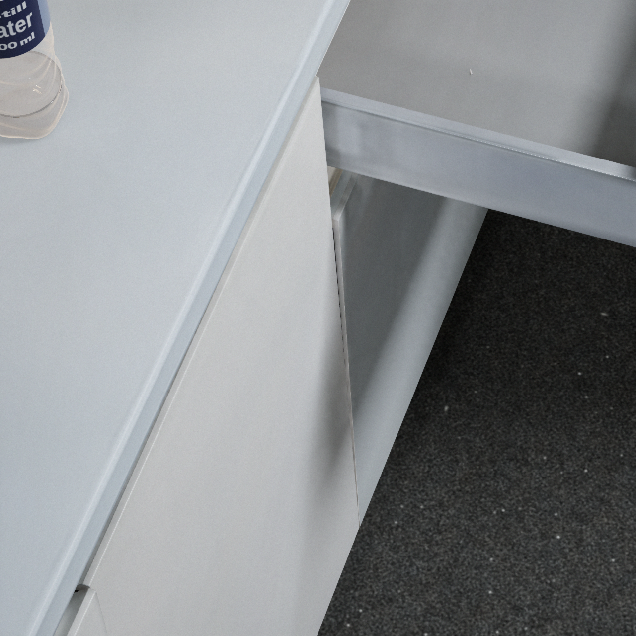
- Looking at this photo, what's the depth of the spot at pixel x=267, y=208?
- 177 centimeters
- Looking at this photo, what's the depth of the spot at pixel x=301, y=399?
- 203 centimeters
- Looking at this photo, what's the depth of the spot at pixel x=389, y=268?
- 221 centimeters
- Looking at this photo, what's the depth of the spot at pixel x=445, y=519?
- 256 centimeters
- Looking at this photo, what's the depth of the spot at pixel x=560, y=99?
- 197 centimeters
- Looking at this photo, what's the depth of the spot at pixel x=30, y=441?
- 158 centimeters
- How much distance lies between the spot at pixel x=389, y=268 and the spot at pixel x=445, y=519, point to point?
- 44 centimeters
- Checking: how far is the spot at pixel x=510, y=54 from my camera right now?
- 200 centimeters
